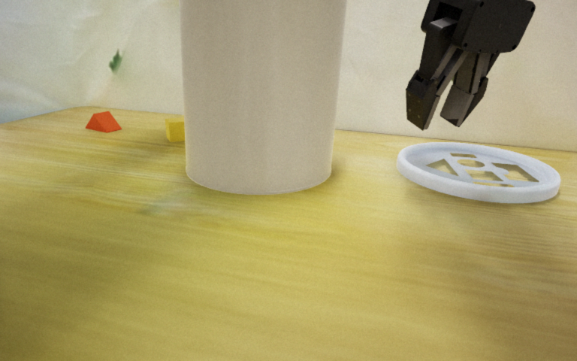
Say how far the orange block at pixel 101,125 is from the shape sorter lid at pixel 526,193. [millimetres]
That's roughly 618 millimetres.

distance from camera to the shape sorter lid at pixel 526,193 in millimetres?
417 millimetres, roughly.

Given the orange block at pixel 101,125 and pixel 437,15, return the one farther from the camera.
The orange block at pixel 101,125 is further.

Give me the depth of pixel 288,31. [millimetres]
Its depth is about 370 millimetres.

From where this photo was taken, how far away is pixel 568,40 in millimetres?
587 millimetres, roughly.

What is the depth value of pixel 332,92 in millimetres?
433 millimetres from the camera.

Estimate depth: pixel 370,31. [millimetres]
Close to 655 millimetres.

